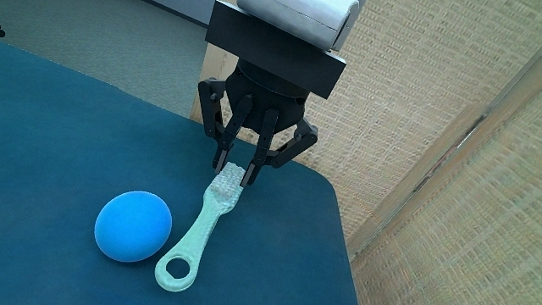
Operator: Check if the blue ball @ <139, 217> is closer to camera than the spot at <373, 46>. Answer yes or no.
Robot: Yes
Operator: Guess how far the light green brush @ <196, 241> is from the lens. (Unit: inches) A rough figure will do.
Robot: 9 inches or so.
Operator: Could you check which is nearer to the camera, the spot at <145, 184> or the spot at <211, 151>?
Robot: the spot at <145, 184>
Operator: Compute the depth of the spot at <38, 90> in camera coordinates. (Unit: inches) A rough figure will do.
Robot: Roughly 15 inches.
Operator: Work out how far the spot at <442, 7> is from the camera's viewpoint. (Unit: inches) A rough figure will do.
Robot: Looks like 15 inches.
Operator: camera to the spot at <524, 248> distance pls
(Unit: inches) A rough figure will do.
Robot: 14 inches, roughly.
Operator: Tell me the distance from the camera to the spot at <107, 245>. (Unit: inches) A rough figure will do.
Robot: It's roughly 8 inches from the lens.
